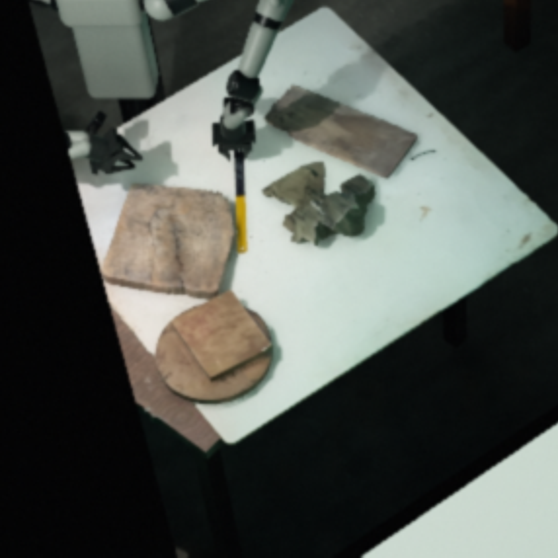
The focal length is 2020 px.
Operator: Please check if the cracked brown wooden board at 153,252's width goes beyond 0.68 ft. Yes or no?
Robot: yes
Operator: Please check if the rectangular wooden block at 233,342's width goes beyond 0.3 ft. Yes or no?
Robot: yes
